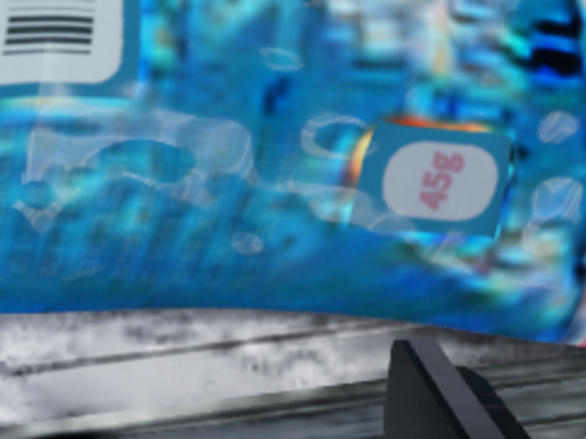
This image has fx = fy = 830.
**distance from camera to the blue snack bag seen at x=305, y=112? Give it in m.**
0.19 metres

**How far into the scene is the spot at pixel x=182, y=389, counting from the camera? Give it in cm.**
21 centimetres

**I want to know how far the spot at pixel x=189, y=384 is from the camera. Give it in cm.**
21 centimetres

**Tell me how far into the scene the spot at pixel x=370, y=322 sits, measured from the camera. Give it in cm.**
22 centimetres

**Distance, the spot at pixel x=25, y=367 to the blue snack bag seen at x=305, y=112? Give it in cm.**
9 centimetres

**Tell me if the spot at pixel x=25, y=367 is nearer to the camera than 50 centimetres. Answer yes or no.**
Yes

